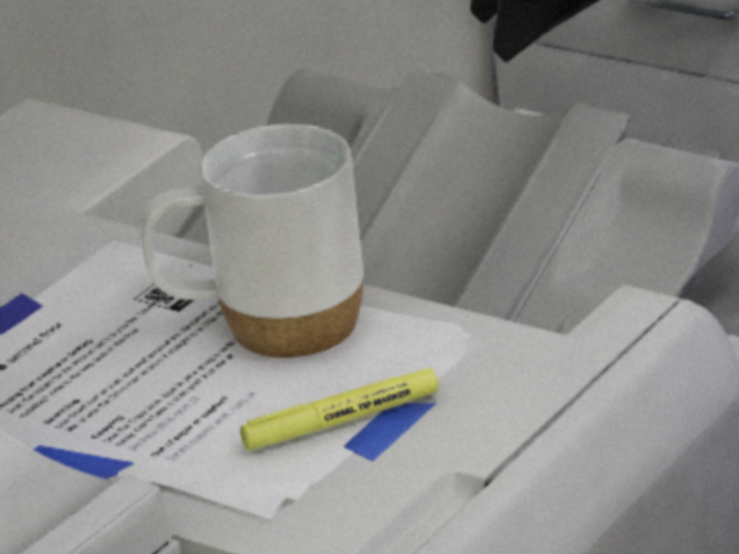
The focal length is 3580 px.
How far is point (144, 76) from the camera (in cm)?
287.3
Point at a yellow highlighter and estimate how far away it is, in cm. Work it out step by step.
Location: (336, 412)
Endpoints: (318, 415), (436, 378)
Size in pixels = sqrt((436 - 318)^2 + (415 - 378)^2) = 124 px
Actual size: about 7.4 cm
Distance = focal length * actual size / size in pixels = 3580 * 7.4 / 124 = 213.6 cm
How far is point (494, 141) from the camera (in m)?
2.37
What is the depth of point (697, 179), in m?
2.27
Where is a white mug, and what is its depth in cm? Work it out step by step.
Location: (290, 290)
Endpoints: (239, 133), (261, 354)
Size in pixels = sqrt((261 - 239)^2 + (354 - 133)^2) = 222 px
Actual size: about 13.1 cm
Distance = focal length * actual size / size in pixels = 3580 * 13.1 / 222 = 211.3 cm
